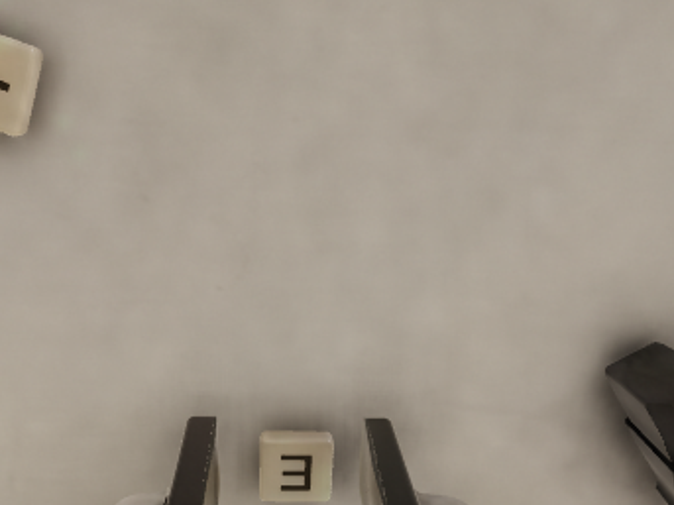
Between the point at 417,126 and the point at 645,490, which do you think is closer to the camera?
the point at 417,126

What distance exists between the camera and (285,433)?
165 mm

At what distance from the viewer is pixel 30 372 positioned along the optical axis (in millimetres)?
155

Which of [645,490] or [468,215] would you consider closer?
[468,215]

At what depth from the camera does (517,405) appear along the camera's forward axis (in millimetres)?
172

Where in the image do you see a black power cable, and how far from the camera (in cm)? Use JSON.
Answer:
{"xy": [665, 411], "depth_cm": 14.8}

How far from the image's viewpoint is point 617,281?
165 millimetres

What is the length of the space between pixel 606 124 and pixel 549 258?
0.107 feet

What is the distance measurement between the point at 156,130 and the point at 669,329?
0.14 meters

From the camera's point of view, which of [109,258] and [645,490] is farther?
[645,490]

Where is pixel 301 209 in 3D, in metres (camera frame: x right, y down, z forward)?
(-0.009, -0.010, 0.152)

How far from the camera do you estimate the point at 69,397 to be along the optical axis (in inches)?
6.23

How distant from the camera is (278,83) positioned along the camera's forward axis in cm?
14.4

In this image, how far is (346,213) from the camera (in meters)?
0.15

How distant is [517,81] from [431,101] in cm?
1.9

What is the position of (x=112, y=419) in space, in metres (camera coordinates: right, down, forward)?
(-0.059, 0.044, 0.161)

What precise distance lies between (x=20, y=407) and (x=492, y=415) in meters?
0.12

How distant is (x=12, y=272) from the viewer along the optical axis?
5.83 inches
